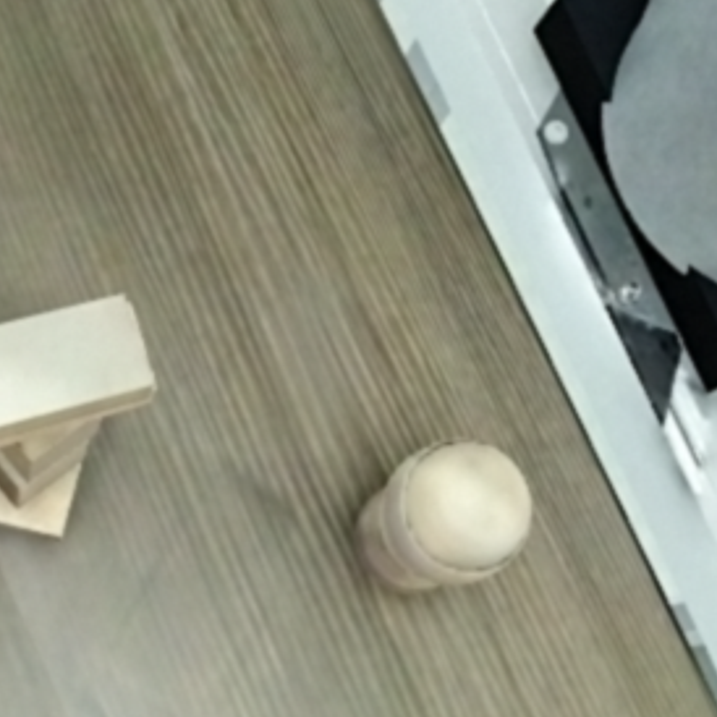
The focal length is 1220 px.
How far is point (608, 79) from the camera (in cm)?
48.6
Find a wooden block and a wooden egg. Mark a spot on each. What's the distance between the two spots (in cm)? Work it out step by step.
Wooden block: pixel (98, 341), depth: about 34.6 cm
Wooden egg: pixel (454, 482), depth: about 38.5 cm
Difference in the image plane: about 11.4 cm
Depth difference = 38.5 - 34.6 = 3.9 cm
Straight-line distance = sqrt(difference in the image plane^2 + depth difference^2) = sqrt(11.4^2 + 3.9^2) = 12.0 cm
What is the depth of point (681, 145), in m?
0.45
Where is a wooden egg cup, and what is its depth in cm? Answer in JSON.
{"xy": [409, 566], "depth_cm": 41.0}
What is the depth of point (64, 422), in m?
0.36
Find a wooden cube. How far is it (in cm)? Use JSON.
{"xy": [22, 454], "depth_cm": 36.8}
